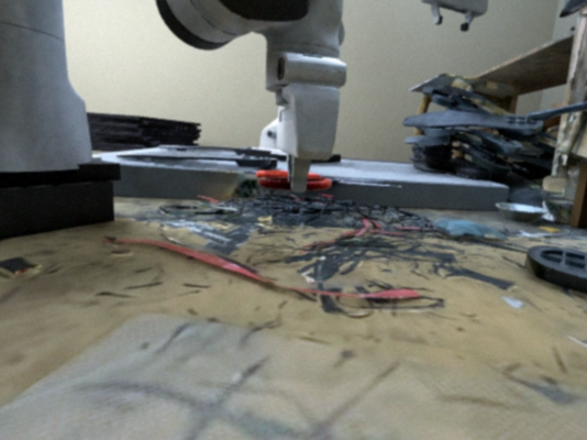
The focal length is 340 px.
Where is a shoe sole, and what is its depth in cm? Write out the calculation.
Pixel: (508, 128)
Edge pixels: (407, 116), (541, 126)
Size in the image = √((541 − 407)² + (126 − 116)²) = 134 px
Actual size ≈ 29.6 cm
Depth = focal length × actual size / size in the image = 340 × 29.6 / 134 = 75.1 cm
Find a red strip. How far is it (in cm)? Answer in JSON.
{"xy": [234, 265], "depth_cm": 30.0}
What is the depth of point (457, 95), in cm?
85.7
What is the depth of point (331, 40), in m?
0.39
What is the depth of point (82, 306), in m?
0.22
